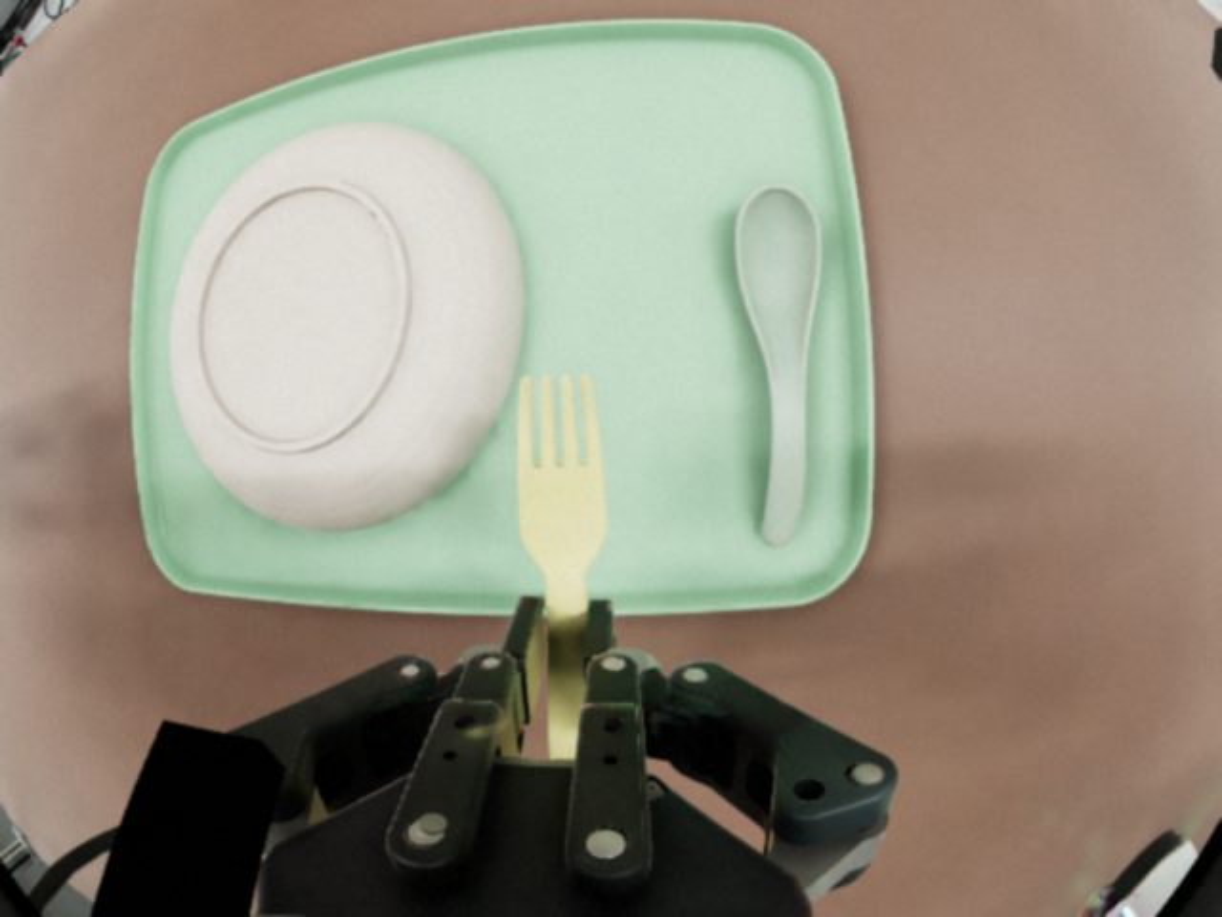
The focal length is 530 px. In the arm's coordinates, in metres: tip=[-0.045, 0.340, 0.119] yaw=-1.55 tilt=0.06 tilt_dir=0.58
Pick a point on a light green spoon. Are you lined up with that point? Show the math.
Light green spoon: pixel (776, 260)
Where the gripper would land: (586, 570)
Gap right in the image ≈ 0.082 m
Gap up in the image ≈ 0.130 m
Image right, in the arm's axes = (cos(yaw), sin(yaw)) = (cos(-1.55), sin(-1.55)) = (0.021, -1.000)
Image up, in the arm's axes = (-sin(yaw), cos(yaw)) = (1.000, 0.021)
Move = gap right × image right + gap up × image up = 0.082 × (0.021, -1.000) + 0.130 × (1.000, 0.021) = (0.132, -0.079) m
Target = tip + move = (-0.045, 0.340) + (0.132, -0.079) = (0.087, 0.261) m
Distance to move = √(0.132² + (-0.079)²) = 0.154 m
Lined up (within 0.02 m)? 0.154 ≥ 0.02, so no
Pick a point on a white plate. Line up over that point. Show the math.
White plate: pixel (287, 394)
Where the gripper would land: (586, 570)
Gap right in the image ≈ -0.123 m
Gap up in the image ≈ 0.080 m
Image right, in the arm's axes = (cos(yaw), sin(yaw)) = (cos(-1.55), sin(-1.55)) = (0.021, -1.000)
Image up, in the arm's axes = (-sin(yaw), cos(yaw)) = (1.000, 0.021)
Move = gap right × image right + gap up × image up = -0.123 × (0.021, -1.000) + 0.080 × (1.000, 0.021) = (0.077, 0.125) m
Target = tip + move = (-0.045, 0.340) + (0.077, 0.125) = (0.032, 0.465) m
Distance to move = √(0.077² + 0.125²) = 0.147 m
Lined up to begin with (within 0.02 m)? 0.147 ≥ 0.02, so no
